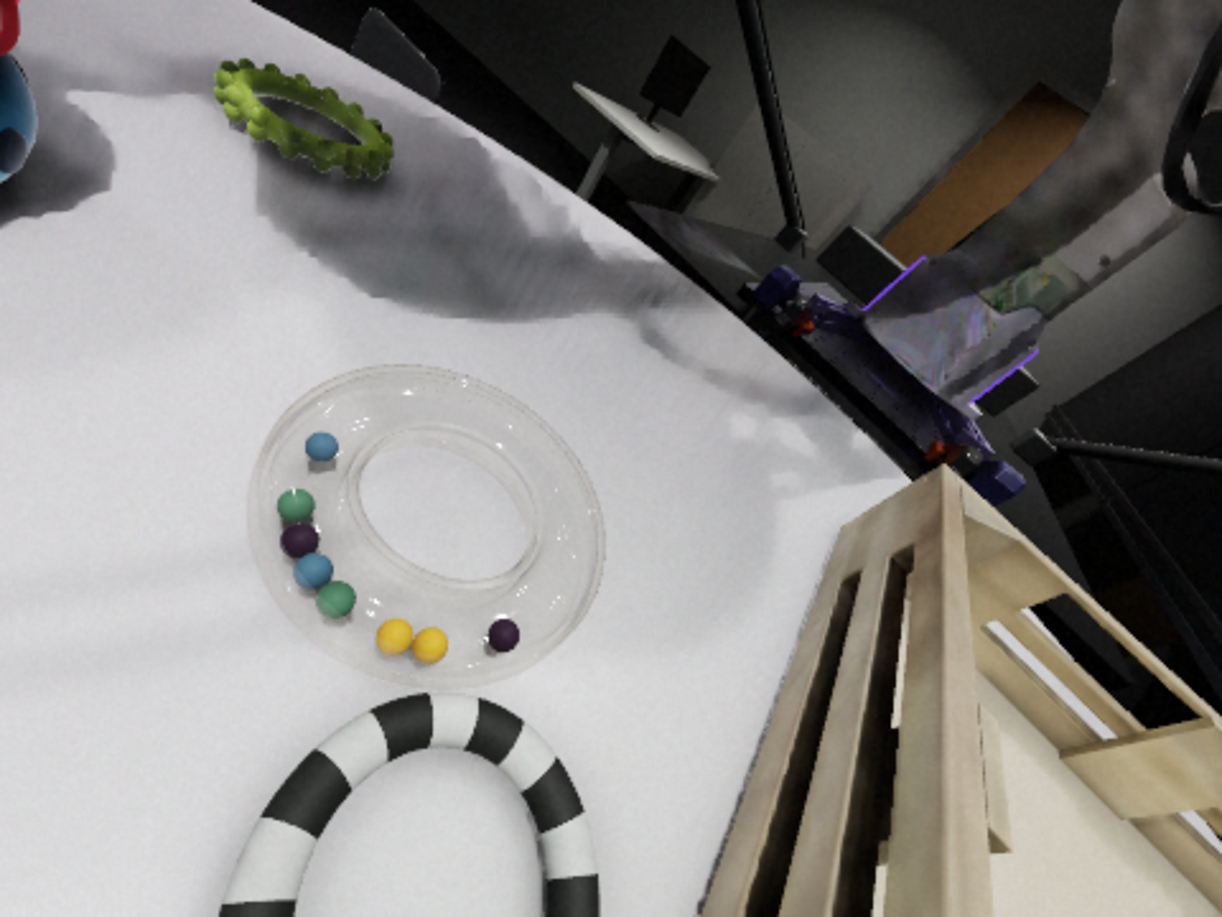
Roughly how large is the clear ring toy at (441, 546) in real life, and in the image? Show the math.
Actual size ≈ 7.5 cm
Endpoints: (295, 400), (549, 654)
Size in the image = √((549 − 295)² + (654 − 400)²) = 359 px
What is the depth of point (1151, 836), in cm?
20.6
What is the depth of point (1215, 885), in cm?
19.9
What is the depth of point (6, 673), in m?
0.076
